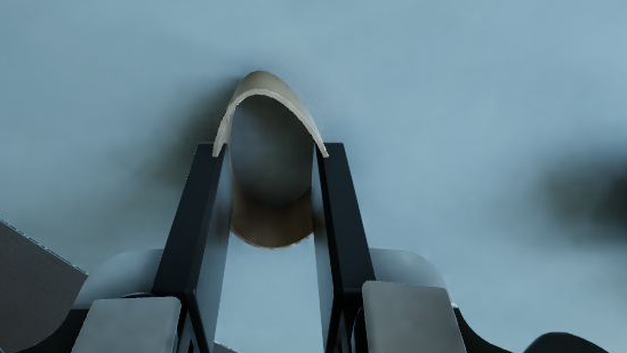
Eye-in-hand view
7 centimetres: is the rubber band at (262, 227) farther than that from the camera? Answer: Yes.
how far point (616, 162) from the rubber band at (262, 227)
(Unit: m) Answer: Approximately 0.099 metres.
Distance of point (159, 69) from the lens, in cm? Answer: Approximately 7.3 centimetres.
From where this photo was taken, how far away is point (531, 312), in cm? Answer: Approximately 16.0 centimetres.
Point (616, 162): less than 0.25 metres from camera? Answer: Yes.
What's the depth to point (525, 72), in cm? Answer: Approximately 8.3 centimetres.
